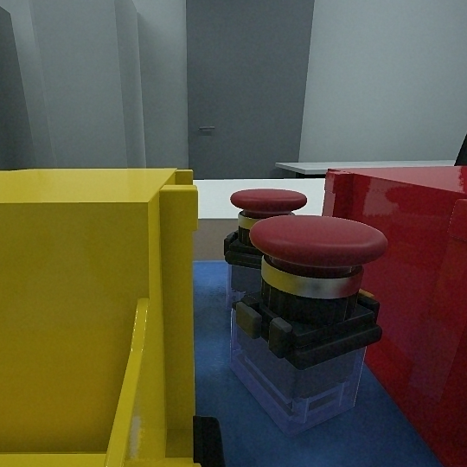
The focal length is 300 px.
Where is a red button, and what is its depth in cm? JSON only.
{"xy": [323, 329], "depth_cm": 8.8}
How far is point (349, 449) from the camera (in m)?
0.09
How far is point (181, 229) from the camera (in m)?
0.07
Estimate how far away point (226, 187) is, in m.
0.91
